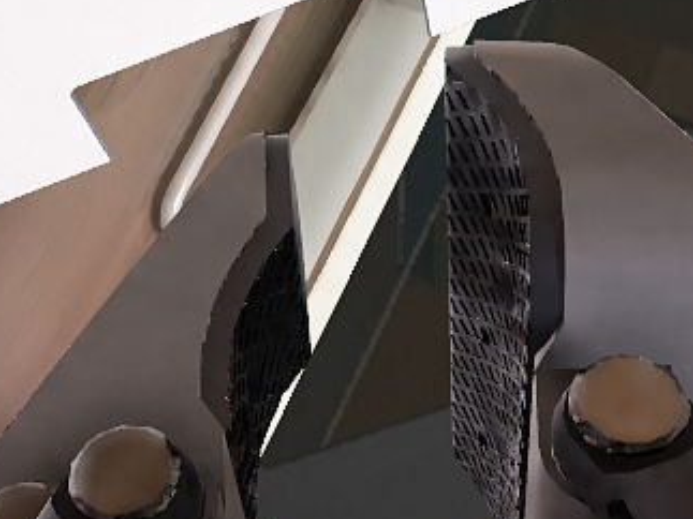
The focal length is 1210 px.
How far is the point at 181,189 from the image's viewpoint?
53.5 cm

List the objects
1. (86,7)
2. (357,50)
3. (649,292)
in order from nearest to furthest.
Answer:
(649,292)
(86,7)
(357,50)

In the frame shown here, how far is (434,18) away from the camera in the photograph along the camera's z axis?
0.383m

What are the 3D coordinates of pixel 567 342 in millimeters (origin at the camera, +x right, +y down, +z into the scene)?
(16, 6, 89)

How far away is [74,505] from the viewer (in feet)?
0.283

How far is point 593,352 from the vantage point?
0.293 feet

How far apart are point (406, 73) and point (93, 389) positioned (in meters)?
0.670

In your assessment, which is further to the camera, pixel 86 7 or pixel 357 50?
pixel 357 50

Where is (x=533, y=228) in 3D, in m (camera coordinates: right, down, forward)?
(0.014, -0.002, 0.087)

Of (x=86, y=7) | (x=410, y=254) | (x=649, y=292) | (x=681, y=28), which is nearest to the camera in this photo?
(x=649, y=292)

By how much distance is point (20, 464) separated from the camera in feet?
0.323

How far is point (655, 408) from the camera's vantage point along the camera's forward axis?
0.263 feet

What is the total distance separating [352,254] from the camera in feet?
1.715

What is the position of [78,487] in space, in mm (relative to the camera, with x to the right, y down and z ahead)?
(-19, 16, 85)

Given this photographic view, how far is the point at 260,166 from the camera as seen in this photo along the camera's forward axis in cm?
11.7

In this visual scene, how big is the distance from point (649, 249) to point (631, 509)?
1.9cm

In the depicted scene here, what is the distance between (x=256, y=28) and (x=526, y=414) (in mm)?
485

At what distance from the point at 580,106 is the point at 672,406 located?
2.5 centimetres

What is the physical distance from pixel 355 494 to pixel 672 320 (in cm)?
39.5

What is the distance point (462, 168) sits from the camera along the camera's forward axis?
0.104m

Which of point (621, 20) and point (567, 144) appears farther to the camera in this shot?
point (621, 20)

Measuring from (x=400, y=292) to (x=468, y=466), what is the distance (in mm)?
373

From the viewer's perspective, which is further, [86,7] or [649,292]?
[86,7]
